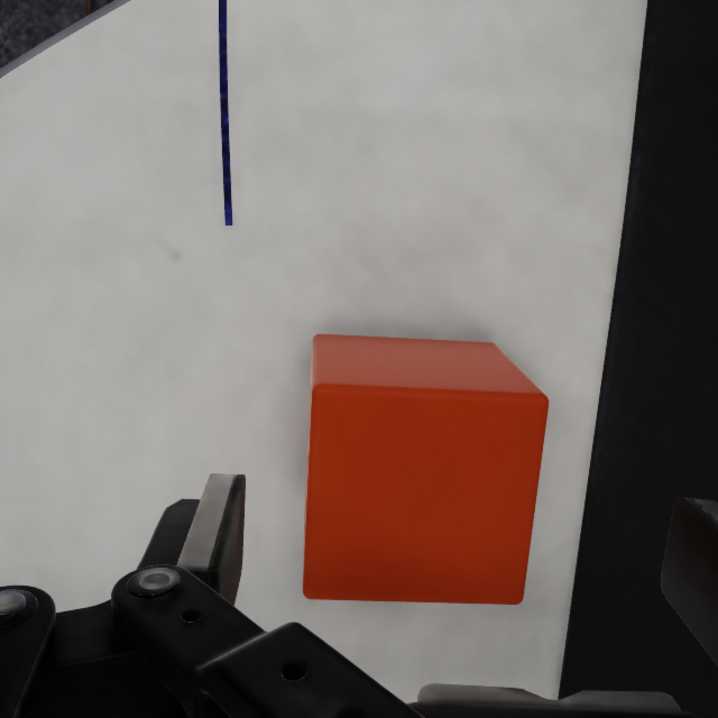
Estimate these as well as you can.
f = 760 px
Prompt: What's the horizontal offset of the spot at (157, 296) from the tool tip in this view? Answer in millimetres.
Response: 71 left

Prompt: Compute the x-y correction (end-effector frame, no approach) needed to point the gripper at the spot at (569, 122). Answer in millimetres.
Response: 35 right, 80 up

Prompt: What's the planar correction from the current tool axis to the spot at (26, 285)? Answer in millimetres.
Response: 104 left, 40 up

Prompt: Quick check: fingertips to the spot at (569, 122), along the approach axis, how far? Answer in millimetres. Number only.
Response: 49

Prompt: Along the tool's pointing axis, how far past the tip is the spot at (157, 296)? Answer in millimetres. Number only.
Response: 46

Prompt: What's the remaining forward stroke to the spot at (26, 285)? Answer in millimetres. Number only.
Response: 45

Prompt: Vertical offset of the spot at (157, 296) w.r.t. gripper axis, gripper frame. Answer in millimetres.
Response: 37 up

